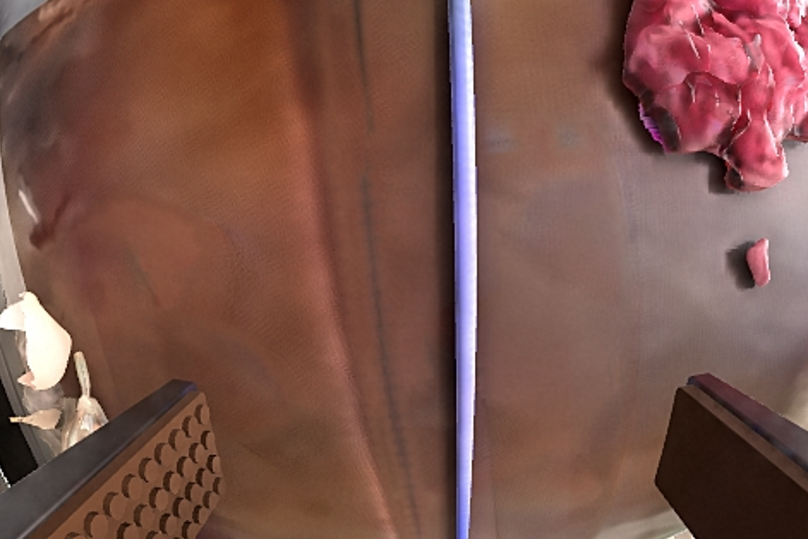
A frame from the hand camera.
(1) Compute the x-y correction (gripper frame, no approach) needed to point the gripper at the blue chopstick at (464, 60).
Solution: 0.3 inches right, then 3.1 inches up.
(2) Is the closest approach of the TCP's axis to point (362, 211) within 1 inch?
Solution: No.
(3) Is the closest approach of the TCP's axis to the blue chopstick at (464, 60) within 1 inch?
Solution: No.
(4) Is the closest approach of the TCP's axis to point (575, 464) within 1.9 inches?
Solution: No.
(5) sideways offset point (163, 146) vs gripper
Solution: 3.7 inches left.
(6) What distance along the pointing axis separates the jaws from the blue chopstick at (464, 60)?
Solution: 2.2 inches.
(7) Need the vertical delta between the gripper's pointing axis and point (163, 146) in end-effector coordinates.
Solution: 2.2 inches up.
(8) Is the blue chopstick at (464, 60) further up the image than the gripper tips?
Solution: Yes.
